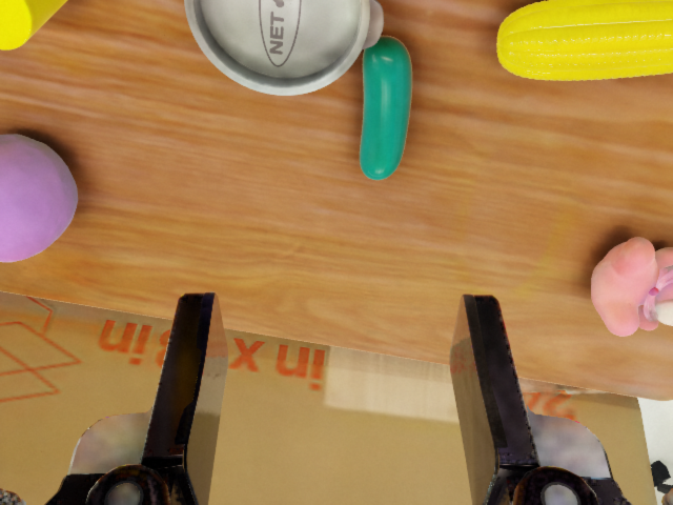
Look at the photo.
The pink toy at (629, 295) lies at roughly 351 millimetres from the camera.
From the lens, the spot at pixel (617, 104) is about 308 millimetres away.
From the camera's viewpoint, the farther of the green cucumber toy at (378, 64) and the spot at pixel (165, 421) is the green cucumber toy at (378, 64).
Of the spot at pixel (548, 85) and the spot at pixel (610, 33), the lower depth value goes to the spot at pixel (610, 33).
